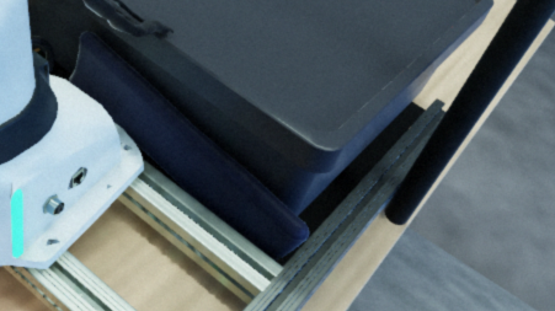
Camera distance of point (x=441, y=124) in metres? No need to be exact.
Answer:
0.57 metres
the depth at point (x=342, y=229) in metres? No need to be exact.
Answer:
0.60 metres
Please tell me the depth of point (x=32, y=3) as seen from the camera. In metres, please. No need to be exact.
Answer:
0.61 metres
